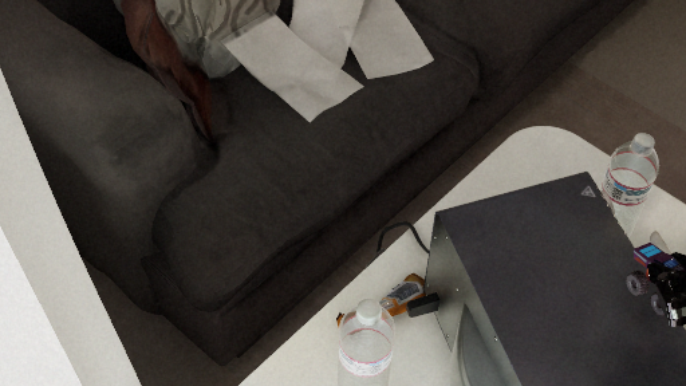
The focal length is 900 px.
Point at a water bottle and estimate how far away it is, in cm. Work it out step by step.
Pixel: (370, 381)
Opposite edges: (337, 354), (392, 356)
Size in pixels = sqrt((392 - 337)^2 + (356 - 354)^2) = 55 px
True size: about 6.3 cm
Depth = focal length * true size / size in pixels = 900 * 6.3 / 55 = 103.1 cm
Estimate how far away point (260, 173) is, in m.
1.724
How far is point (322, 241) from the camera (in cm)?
187.0
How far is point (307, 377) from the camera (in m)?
1.150
